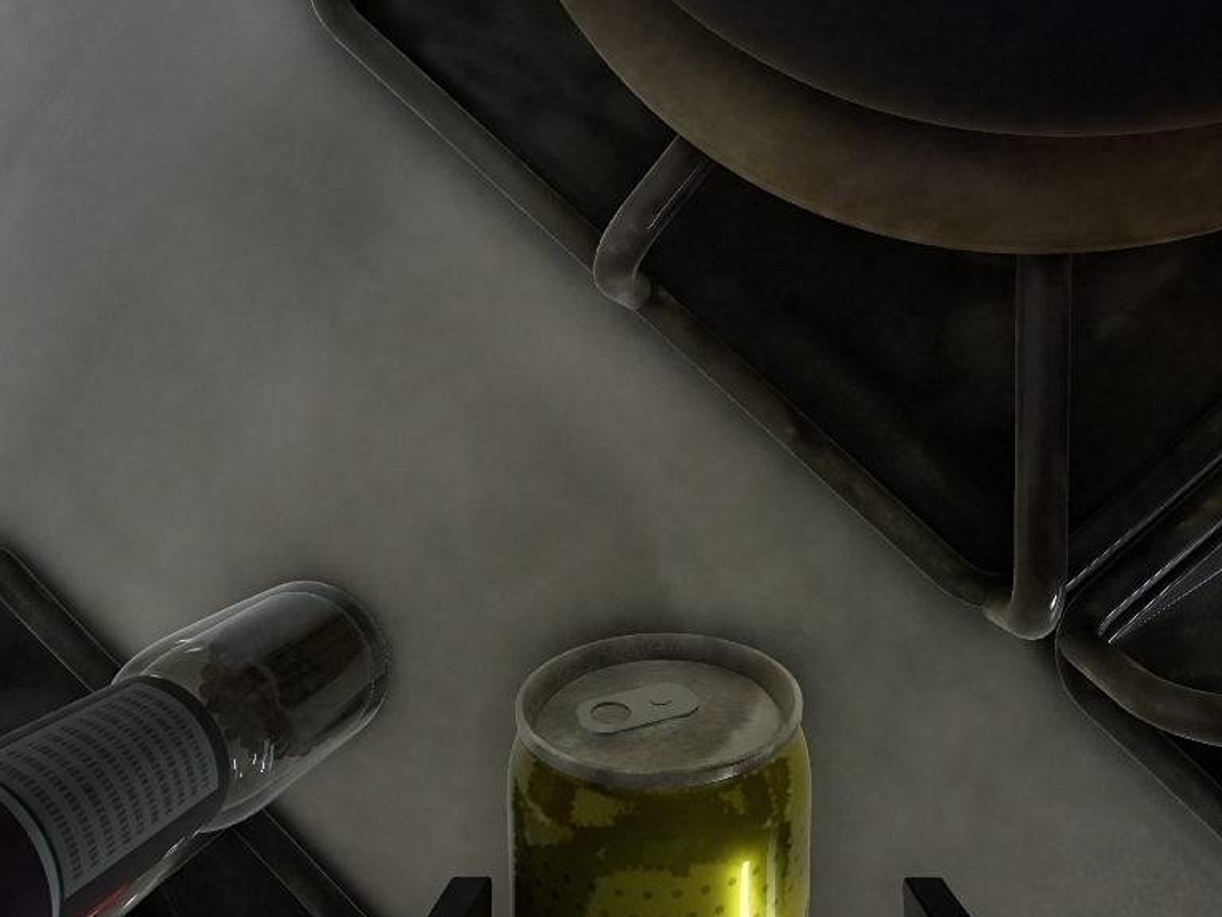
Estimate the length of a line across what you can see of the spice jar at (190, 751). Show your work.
Real size ~ 3.9 cm
Edges: (133, 656), (234, 824)
Apparent size = sqrt((234 - 133)**2 + (824 - 656)**2) = 196 px
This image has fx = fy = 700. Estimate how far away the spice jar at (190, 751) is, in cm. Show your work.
Distance from the camera = focal length * real size / apparent size = 700 * 3.9 / 196 = 13.9 cm
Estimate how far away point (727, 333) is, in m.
0.154
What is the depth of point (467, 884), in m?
0.123
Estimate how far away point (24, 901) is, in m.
0.097
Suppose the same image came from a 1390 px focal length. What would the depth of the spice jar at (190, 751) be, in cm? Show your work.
Distance from the camera = focal length * real size / apparent size = 1390 * 3.9 / 196 = 27.7 cm
